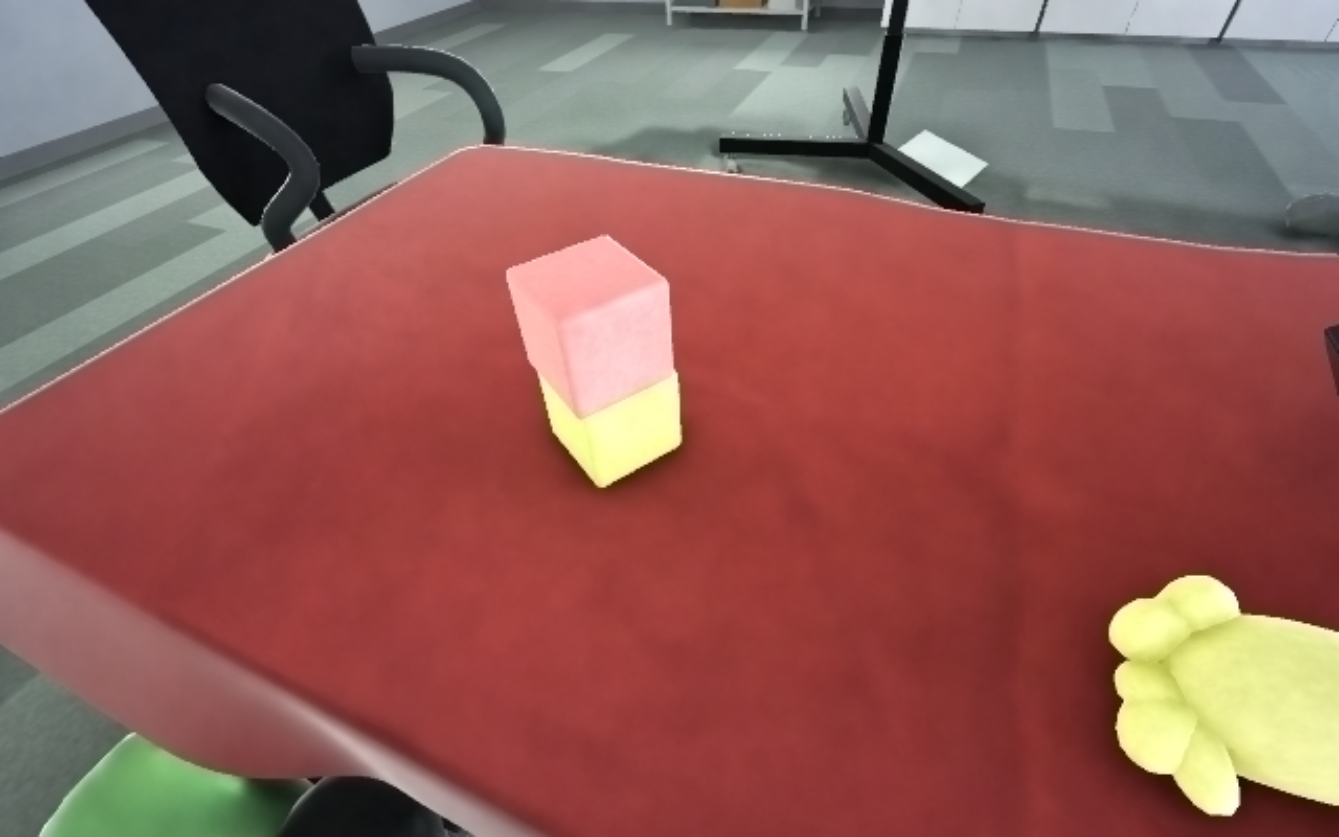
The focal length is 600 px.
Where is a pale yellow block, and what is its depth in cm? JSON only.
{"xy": [653, 434], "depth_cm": 34.7}
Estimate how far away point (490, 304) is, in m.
0.497
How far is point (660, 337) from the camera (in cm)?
30.2
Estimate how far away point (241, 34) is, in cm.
103.8
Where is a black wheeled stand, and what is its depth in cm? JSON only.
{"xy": [965, 204], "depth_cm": 189.0}
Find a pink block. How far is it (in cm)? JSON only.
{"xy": [620, 340], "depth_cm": 28.7}
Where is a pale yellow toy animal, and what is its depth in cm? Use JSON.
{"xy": [1210, 676], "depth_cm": 21.8}
